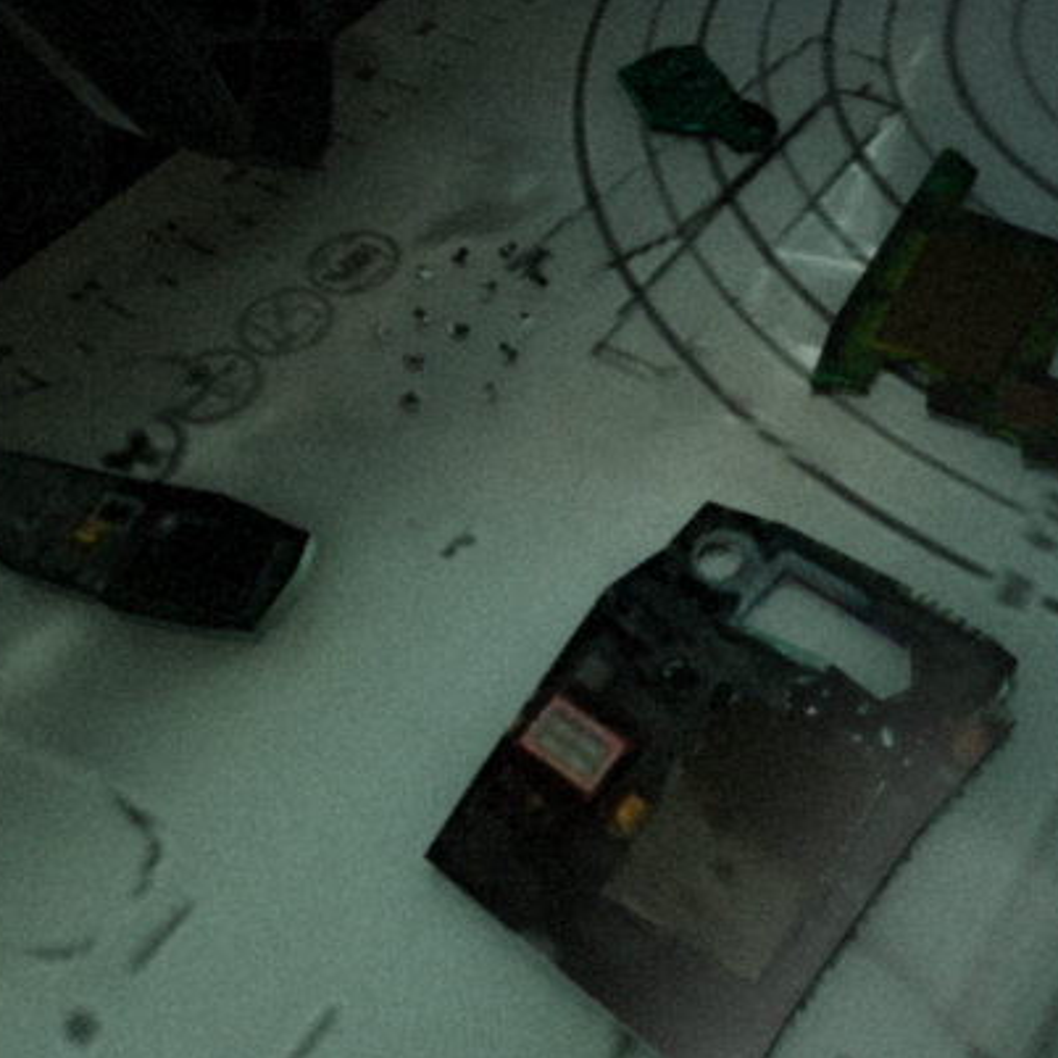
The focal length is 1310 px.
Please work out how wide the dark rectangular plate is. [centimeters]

Around 5.2 cm, I'd say.

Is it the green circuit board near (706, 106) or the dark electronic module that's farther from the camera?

The green circuit board, by depth.

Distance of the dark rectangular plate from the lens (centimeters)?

Approximately 16.2 cm.

